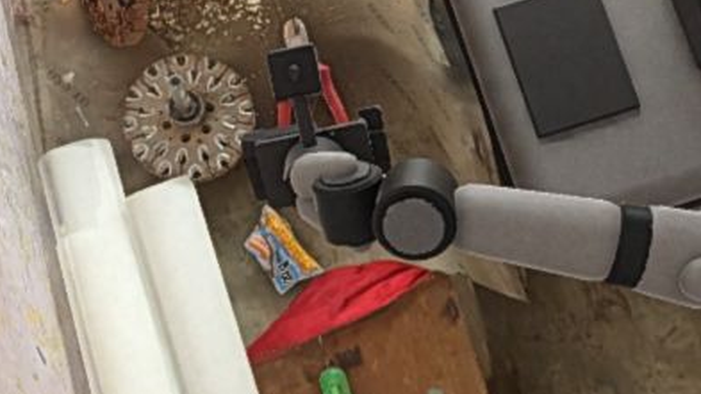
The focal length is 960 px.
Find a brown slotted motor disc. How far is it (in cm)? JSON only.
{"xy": [177, 90], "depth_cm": 90.1}
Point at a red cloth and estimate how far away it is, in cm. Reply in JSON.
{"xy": [309, 311], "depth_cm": 101.3}
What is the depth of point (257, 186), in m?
0.900
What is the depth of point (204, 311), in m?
0.940
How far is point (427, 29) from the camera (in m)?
1.125
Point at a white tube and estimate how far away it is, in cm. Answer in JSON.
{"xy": [166, 218], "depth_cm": 95.0}
